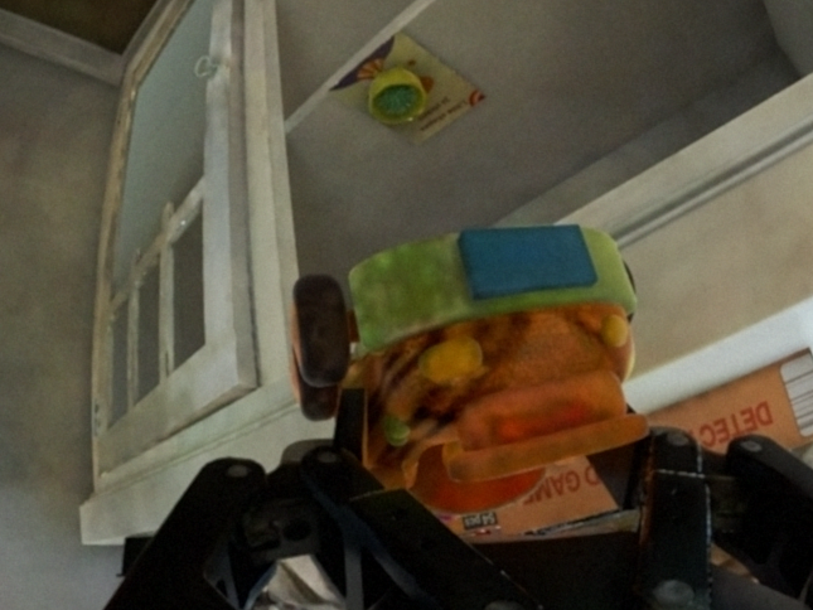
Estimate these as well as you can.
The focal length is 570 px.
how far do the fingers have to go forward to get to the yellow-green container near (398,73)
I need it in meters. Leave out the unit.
0.409
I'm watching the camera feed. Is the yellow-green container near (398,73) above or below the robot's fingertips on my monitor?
above
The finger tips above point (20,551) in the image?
yes
